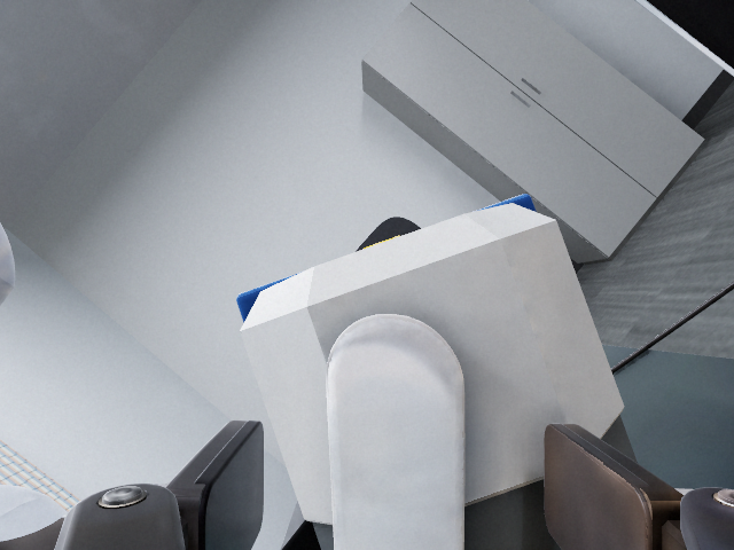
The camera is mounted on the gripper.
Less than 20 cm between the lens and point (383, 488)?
Yes.
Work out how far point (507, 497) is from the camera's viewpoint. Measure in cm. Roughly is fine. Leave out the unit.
12
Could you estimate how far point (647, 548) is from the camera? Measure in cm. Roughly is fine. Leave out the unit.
7
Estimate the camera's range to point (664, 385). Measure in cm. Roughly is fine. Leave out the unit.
35
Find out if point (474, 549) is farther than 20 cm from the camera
No.
